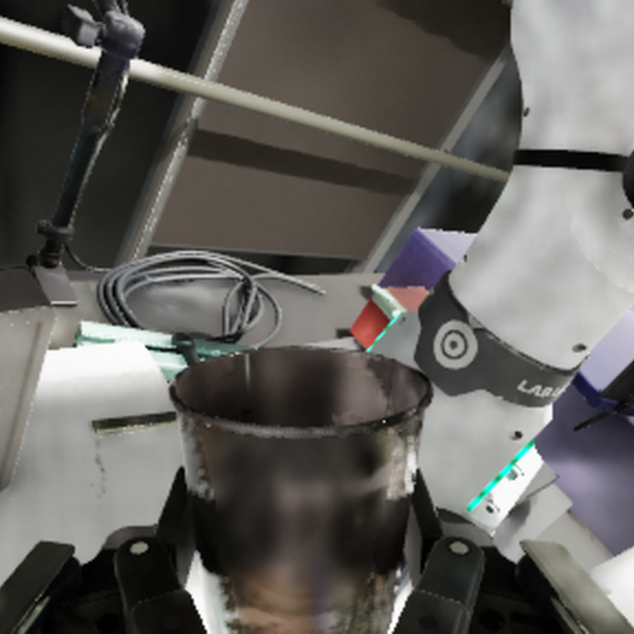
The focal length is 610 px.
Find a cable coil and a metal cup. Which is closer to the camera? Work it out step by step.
Cable coil: pixel (128, 320), depth ≈ 54.2 cm
Metal cup: pixel (263, 432), depth ≈ 13.3 cm
Compare the depths: 13.3 < 54.2
Closer: metal cup
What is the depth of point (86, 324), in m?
0.449
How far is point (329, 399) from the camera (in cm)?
20.1
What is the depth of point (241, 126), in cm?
148.5
